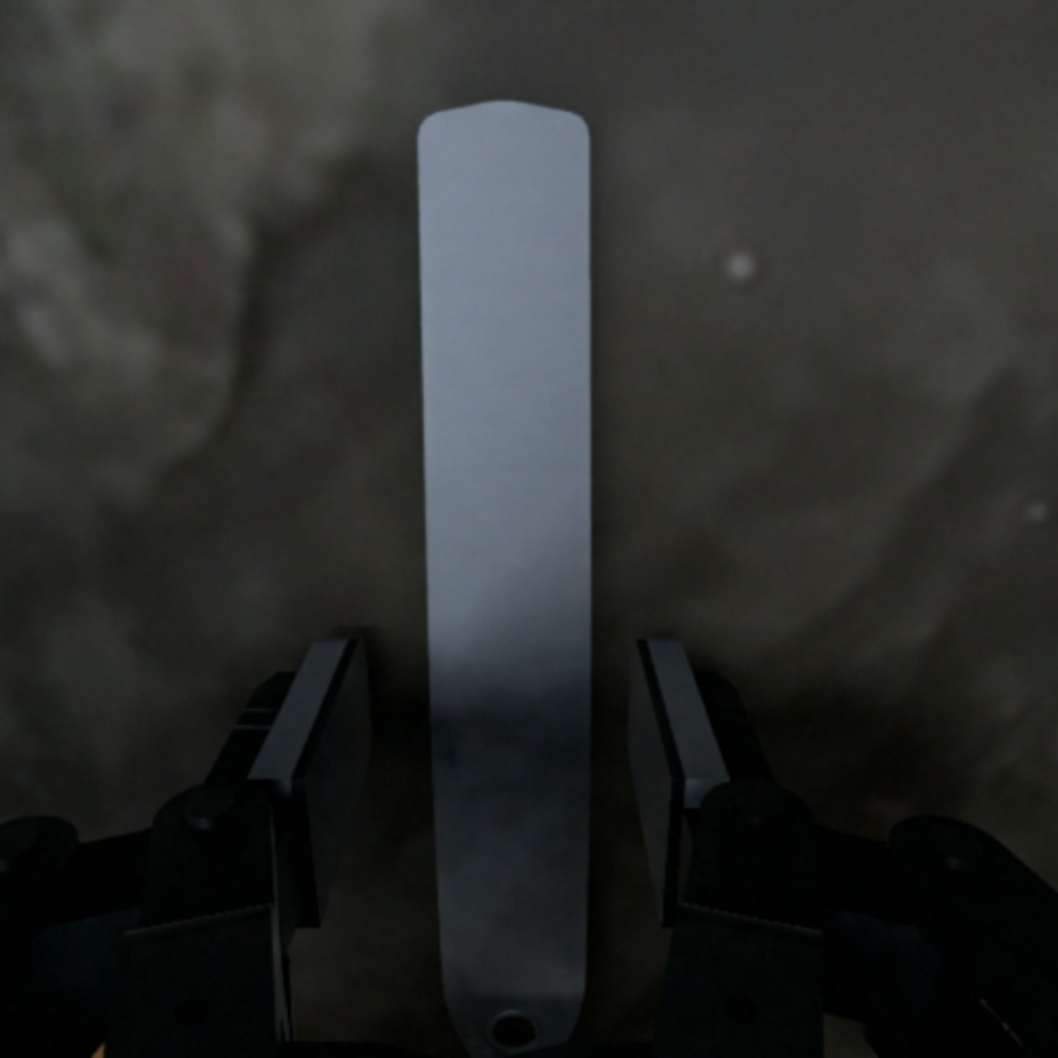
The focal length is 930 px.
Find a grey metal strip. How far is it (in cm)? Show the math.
Pixel: (501, 734)
Edge pixels: (425, 578), (590, 578)
Apparent span = 590 - 425 = 165 px
Real span: about 2.5 cm
Distance from the camera = focal length * real span / apparent span = 930 * 2.5 / 165 = 14.1 cm
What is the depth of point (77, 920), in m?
0.091
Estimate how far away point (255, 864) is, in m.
0.092
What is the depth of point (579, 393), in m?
0.128
